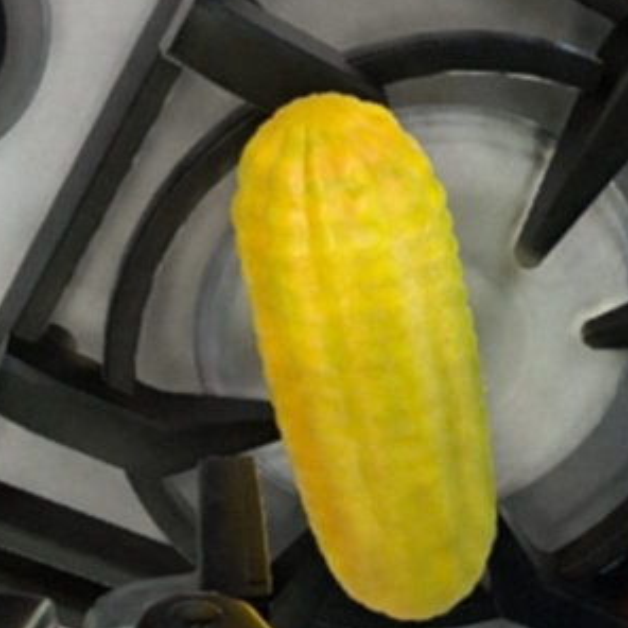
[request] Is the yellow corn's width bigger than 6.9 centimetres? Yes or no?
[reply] No.
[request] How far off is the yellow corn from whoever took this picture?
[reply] 17.8 centimetres.
